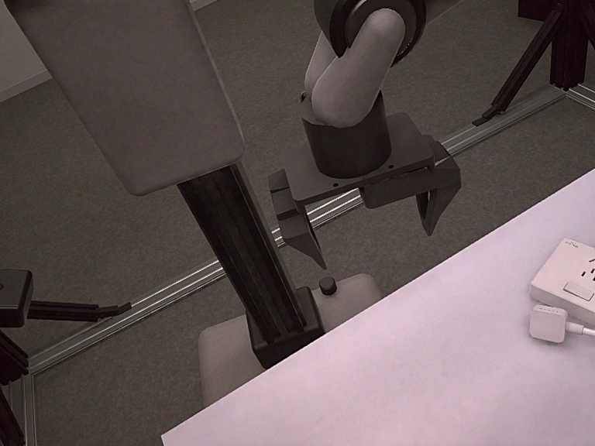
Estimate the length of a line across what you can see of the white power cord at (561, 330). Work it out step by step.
Actual size ≈ 3.7 cm
Opposite edges: (559, 342), (565, 310)
Apparent size = √((565 - 559)² + (342 - 310)²) = 33 px
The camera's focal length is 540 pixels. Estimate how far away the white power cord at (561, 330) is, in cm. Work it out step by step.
Depth = focal length × actual size / apparent size = 540 × 3.7 / 33 = 60.5 cm
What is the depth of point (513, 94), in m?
1.863
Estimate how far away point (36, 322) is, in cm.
182.1
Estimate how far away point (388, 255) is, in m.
1.615
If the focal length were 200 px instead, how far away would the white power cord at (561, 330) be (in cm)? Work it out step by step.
Depth = focal length × actual size / apparent size = 200 × 3.7 / 33 = 22.4 cm
